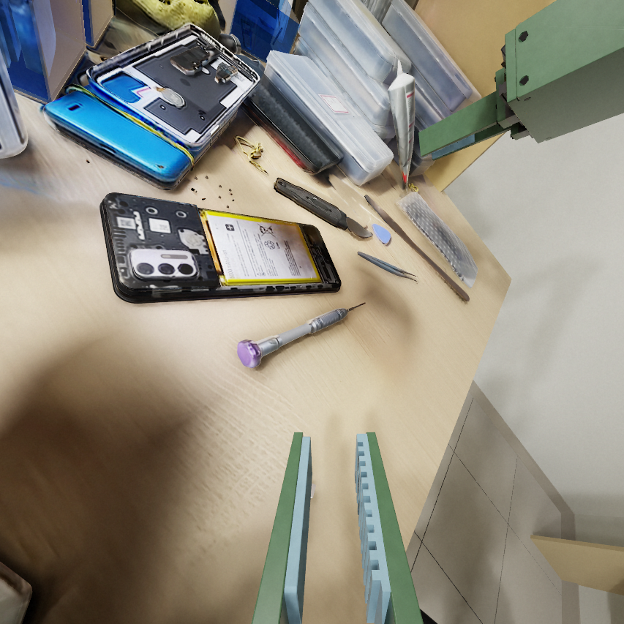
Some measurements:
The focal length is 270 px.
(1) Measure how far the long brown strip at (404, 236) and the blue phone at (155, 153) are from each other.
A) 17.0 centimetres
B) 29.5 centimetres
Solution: B)
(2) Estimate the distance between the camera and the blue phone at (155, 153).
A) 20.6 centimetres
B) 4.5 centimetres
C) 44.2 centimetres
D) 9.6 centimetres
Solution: A)
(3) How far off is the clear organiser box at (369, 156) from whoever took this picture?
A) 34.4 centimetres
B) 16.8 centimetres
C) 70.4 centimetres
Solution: A)
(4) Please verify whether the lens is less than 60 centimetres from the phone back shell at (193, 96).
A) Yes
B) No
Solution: A)
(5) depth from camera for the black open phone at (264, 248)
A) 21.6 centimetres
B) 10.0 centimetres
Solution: A)
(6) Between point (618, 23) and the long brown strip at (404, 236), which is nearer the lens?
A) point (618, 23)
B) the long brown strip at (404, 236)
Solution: A)
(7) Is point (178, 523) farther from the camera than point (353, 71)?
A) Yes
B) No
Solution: B)
